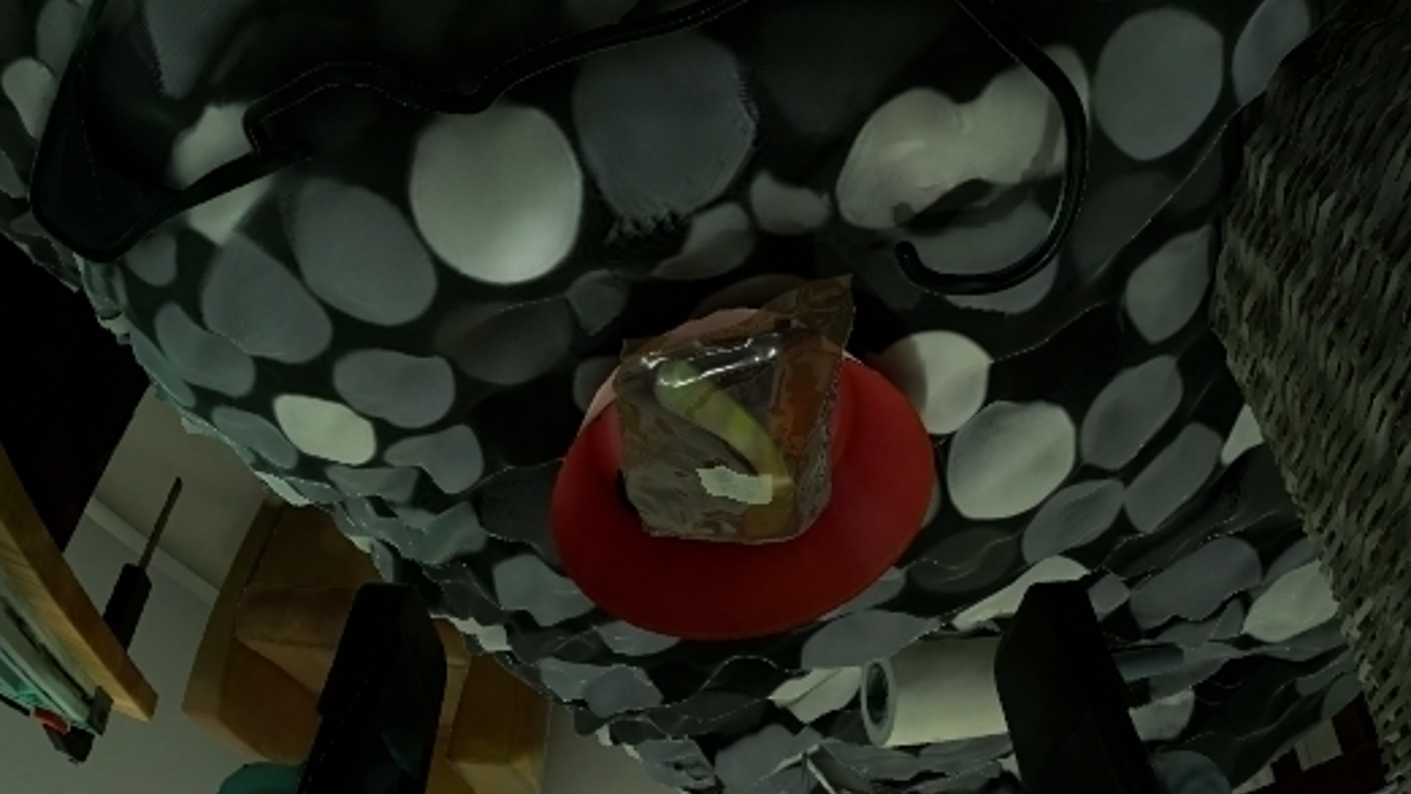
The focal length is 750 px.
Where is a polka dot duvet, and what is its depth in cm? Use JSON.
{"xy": [445, 521], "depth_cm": 29.9}
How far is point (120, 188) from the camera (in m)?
0.163
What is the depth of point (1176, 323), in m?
0.227
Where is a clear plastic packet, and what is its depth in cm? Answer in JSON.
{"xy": [765, 394], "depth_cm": 17.0}
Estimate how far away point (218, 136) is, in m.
0.159
